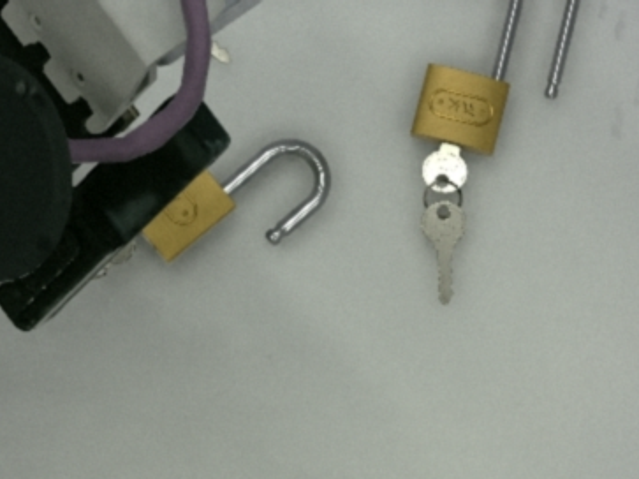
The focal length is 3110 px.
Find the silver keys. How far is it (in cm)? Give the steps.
Location: (453, 164)
Edge pixels: (441, 301), (446, 142)
Apparent size = √((446 − 441)² + (301 − 142)²) = 159 px
Physical size ≈ 5.5 cm
Depth = focal length × physical size ÷ apparent size = 3110 × 5.5 ÷ 159 = 107.6 cm
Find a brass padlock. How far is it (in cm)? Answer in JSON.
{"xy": [168, 240], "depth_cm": 107.4}
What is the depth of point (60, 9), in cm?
83.0
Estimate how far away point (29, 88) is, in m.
0.771
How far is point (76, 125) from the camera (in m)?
0.851
